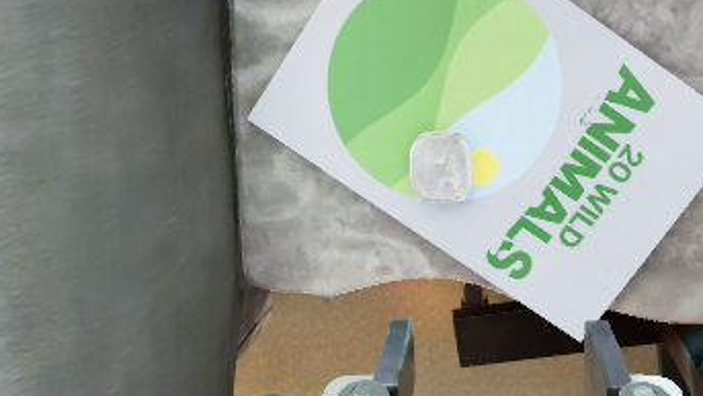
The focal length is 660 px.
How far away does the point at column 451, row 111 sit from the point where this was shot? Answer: 35.2 cm.
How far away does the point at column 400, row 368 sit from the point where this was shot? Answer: 17.6 cm.
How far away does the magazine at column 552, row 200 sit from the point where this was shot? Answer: 35.4 cm.
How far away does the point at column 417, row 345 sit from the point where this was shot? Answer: 104.3 cm.
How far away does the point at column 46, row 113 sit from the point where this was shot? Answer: 28.0 cm.
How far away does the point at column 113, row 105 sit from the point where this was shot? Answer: 29.6 cm.
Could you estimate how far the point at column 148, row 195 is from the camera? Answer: 31.7 cm.
